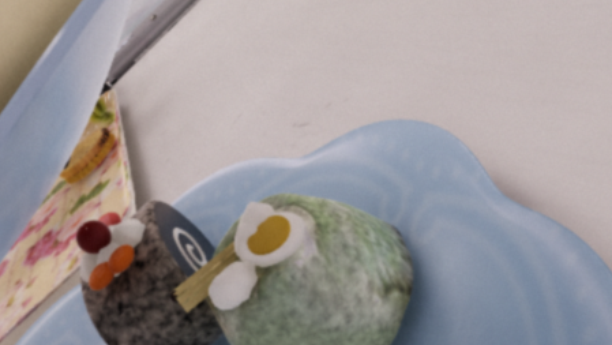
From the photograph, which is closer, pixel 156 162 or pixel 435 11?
pixel 435 11

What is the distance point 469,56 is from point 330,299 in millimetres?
132

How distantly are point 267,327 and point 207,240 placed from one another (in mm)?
96

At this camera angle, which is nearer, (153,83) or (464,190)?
(464,190)

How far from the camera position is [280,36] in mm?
418

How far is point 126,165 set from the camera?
0.373 metres

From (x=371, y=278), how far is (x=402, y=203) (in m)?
0.034

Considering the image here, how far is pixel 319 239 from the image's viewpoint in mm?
158

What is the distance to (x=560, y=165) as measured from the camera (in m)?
0.176

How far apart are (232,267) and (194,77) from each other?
347 mm

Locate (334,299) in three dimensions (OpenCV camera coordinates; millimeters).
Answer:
(7, 30, 154)

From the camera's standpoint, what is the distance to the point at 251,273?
155 mm

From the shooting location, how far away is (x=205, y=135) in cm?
37.8

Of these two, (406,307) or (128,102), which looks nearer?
(406,307)

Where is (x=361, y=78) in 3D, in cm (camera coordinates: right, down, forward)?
(2.5, -4.2, 29.5)

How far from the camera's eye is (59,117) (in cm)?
7.8

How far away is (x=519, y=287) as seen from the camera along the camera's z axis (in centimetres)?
13.6
